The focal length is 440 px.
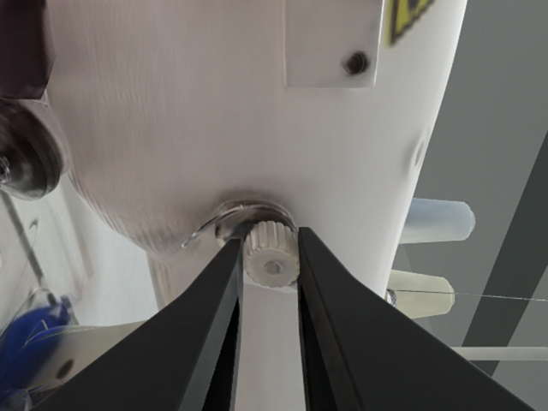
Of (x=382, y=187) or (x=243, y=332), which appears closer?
(x=382, y=187)

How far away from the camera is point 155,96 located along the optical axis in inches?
4.33

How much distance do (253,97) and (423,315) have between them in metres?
0.550

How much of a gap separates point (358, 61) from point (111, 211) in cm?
8.8

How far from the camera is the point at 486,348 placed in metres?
0.665

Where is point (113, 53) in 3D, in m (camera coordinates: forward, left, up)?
(0.110, 0.040, 0.038)

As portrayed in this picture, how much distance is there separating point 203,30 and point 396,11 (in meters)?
0.043

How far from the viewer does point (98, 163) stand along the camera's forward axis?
0.130 meters

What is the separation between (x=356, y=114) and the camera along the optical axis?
10.9cm

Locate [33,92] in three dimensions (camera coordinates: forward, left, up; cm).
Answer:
(11.5, 6.2, 2.9)

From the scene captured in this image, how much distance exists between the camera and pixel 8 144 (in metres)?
0.122

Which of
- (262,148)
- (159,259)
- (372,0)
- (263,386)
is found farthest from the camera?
(263,386)

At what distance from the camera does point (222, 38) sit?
3.83 inches

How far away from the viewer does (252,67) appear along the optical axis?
0.328 ft

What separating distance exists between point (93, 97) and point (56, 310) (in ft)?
0.967

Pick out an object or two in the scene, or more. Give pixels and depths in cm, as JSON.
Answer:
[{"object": "sewing machine tension knob", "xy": [268, 261], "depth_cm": 10.5}, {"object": "thread stand", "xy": [492, 354], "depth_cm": 66.0}]

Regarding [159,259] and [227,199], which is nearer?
[227,199]

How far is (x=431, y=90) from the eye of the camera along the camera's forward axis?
0.120 meters
